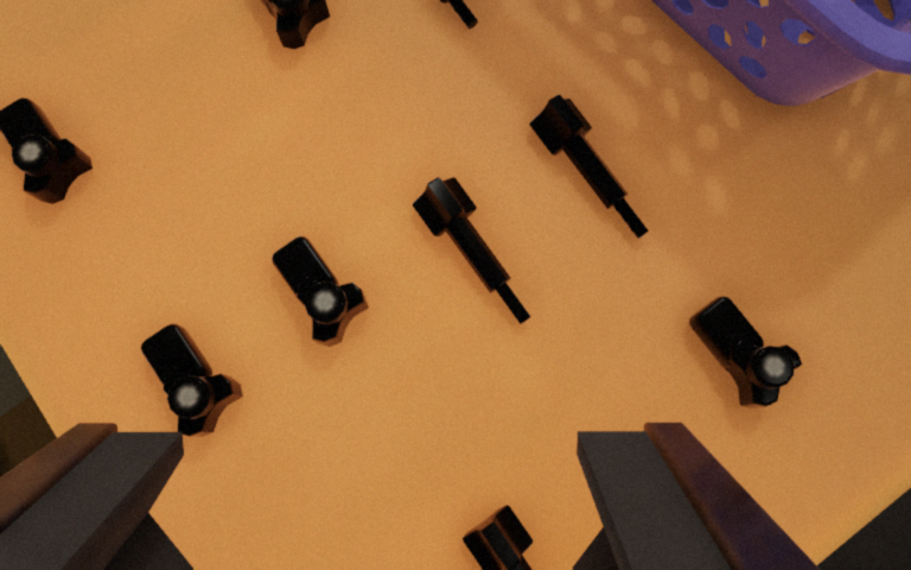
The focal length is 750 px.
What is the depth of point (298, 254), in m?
0.207
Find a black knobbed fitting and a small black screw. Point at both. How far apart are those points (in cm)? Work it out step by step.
Black knobbed fitting: pixel (752, 381), depth ≈ 19.7 cm
Small black screw: pixel (434, 209), depth ≈ 21.1 cm
Offset across the image ≈ 9.6 cm
Depth offset = 21.1 − 19.7 = 1.4 cm
Total distance = √(offset across the image² + depth offset²) = √(9.6² + 1.4²) = 9.7 cm
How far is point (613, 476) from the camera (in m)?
0.072
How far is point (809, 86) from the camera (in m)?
0.203
